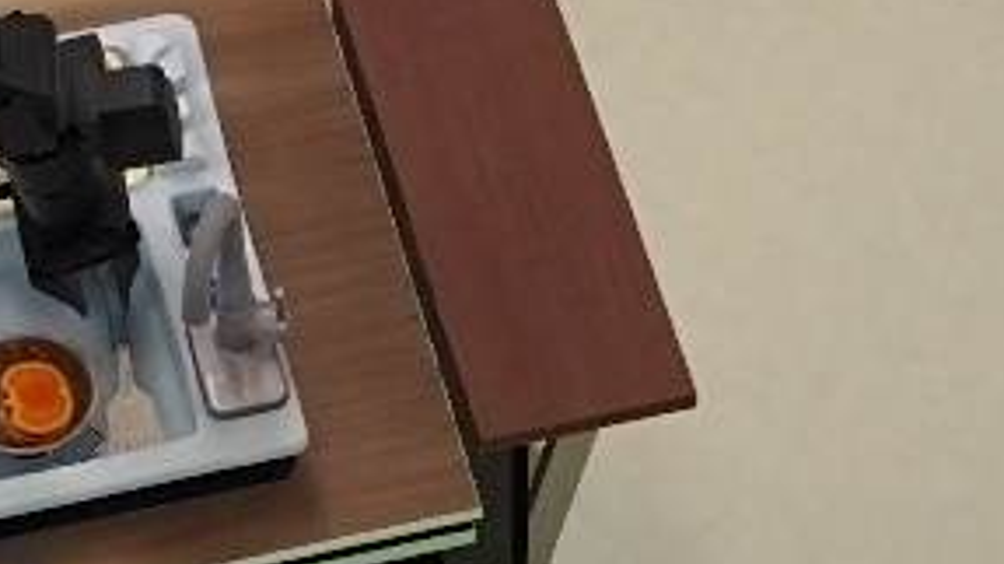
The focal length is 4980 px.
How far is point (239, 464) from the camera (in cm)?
336.3
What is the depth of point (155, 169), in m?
3.52
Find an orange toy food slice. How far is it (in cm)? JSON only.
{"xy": [36, 404], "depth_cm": 340.7}
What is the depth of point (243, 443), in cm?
336.5
